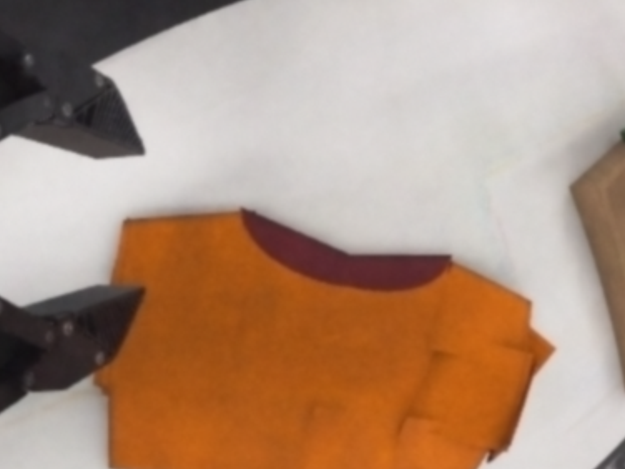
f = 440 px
camera distance: the shirt at (201,381) less than the surface at (580,88)?
1) No 2) Yes
=> 2) Yes
What depth would a depth sensor at the camera report for the surface at (296,446)?
1) 0.30 m 2) 0.65 m 3) 1.41 m 4) 0.14 m
=> 1) 0.30 m
How far do you reckon the surface at (580,167) is from the shirt at (201,381)?
1) 0.40 m 2) 0.87 m
=> 1) 0.40 m
depth of the surface at (580,167)
1) 0.38 m 2) 0.77 m 3) 1.57 m
=> 1) 0.38 m
Which of the two, the surface at (50,0) or the surface at (494,411), is further from the camera?
1) the surface at (494,411) 2) the surface at (50,0)
=> 2) the surface at (50,0)
I need the actual distance from the surface at (296,446) to the surface at (50,0), not the on-screen one.
1) 2.34 m 2) 0.88 m 3) 3.83 m 4) 1.43 m
=> 2) 0.88 m
